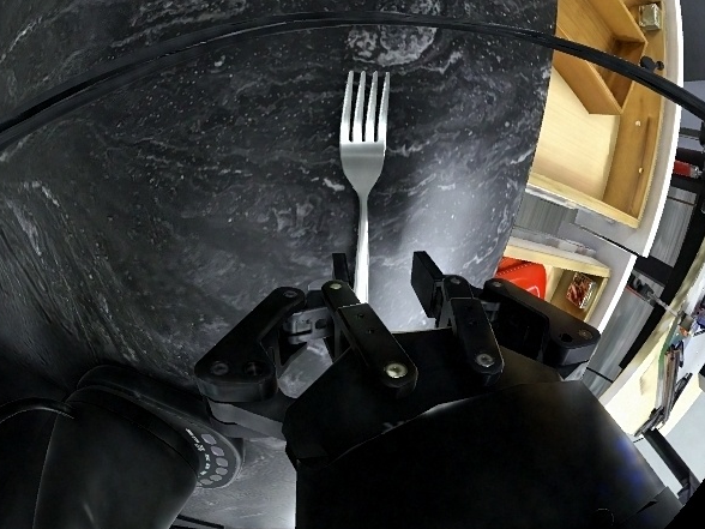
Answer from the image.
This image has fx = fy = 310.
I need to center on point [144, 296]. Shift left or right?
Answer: left
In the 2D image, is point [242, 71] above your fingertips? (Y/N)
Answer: Y
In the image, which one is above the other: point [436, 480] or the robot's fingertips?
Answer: the robot's fingertips
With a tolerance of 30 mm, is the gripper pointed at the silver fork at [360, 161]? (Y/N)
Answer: N
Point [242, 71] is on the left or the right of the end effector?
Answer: left
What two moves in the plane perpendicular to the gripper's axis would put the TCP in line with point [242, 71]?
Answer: left: 76 mm; up: 111 mm
